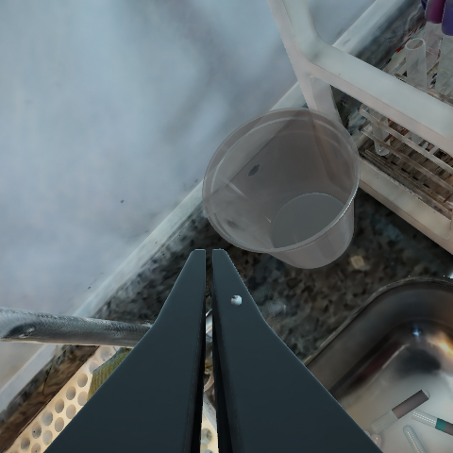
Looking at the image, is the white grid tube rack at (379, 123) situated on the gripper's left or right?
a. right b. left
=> a
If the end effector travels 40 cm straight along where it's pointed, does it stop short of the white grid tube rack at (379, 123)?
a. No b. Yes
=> a
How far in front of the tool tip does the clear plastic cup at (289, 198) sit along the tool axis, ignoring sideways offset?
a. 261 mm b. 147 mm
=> a
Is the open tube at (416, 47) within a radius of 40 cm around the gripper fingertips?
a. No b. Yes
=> b
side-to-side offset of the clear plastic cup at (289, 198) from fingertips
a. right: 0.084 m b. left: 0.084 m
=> a
